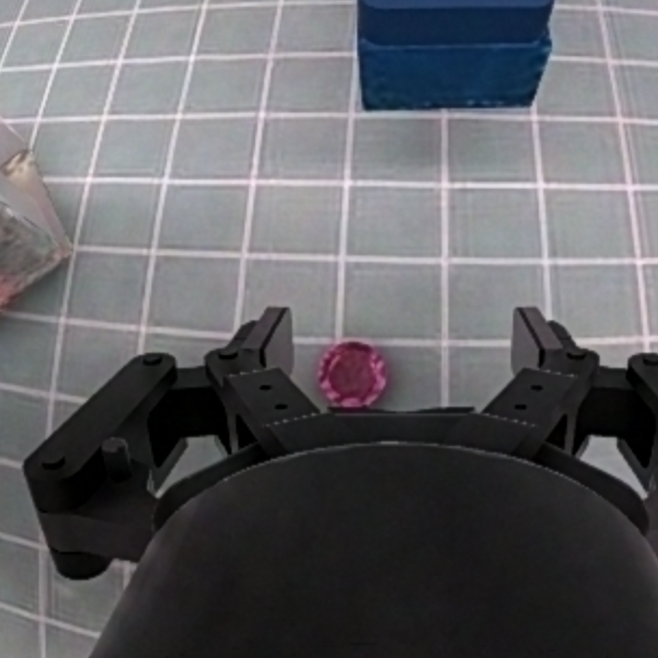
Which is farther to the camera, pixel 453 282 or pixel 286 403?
pixel 453 282

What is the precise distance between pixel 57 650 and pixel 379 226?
274mm

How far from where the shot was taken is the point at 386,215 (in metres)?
0.293

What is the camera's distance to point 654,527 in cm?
9.3

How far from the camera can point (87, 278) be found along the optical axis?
30.7 centimetres

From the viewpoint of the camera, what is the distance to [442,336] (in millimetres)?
279

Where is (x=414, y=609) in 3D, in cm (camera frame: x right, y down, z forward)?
(0.6, 2.2, 4.5)

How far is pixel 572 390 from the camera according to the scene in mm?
122

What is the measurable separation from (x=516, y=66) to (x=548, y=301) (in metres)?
0.126

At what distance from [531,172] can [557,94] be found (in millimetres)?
50

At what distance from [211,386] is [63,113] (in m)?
0.260

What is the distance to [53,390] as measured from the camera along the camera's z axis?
0.979ft

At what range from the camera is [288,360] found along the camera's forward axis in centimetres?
19.3

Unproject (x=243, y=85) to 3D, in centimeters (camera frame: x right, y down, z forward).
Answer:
(-4.9, -13.0, 31.8)

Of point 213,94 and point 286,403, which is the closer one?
point 286,403

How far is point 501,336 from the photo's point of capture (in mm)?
275

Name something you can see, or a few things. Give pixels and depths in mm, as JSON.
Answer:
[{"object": "blue box", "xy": [468, 5], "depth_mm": 155}]

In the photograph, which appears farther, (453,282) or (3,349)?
(3,349)
